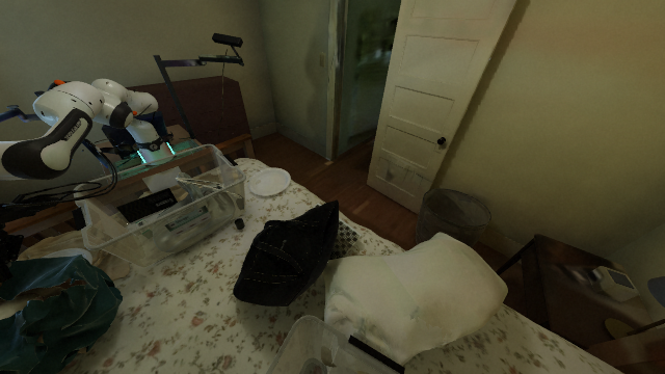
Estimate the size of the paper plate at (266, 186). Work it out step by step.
Real size: about 25.2 cm
Opposite edges: (248, 182), (289, 182)
Apparent size = 289 - 248 = 41 px
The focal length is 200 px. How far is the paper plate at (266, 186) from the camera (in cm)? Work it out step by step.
Distance from the camera = focal length * real size / apparent size = 200 * 25.2 / 41 = 122.9 cm
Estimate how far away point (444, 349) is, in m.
0.679
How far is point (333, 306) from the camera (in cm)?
55.1
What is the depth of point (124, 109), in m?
0.801
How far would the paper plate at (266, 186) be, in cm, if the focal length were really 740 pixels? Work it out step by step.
Distance from the camera = focal length * real size / apparent size = 740 * 25.2 / 41 = 454.8 cm
